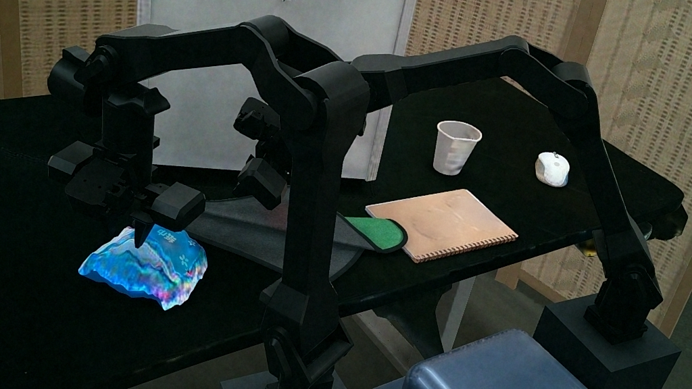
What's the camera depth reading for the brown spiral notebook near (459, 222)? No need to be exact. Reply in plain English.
The z-distance from the camera to the brown spiral notebook near (459, 222) is 1.3 meters.
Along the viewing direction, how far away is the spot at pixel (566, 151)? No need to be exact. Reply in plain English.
The distance between the lens and the spot at pixel (566, 151) is 1.6 meters.
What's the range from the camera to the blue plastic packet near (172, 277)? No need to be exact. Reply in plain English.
The distance from the camera to the blue plastic packet near (172, 277) comes out to 1.0 meters.
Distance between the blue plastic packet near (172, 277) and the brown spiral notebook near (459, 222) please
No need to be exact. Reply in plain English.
The estimated distance from the brown spiral notebook near (459, 222) to the blue plastic packet near (172, 277) is 0.5 meters.
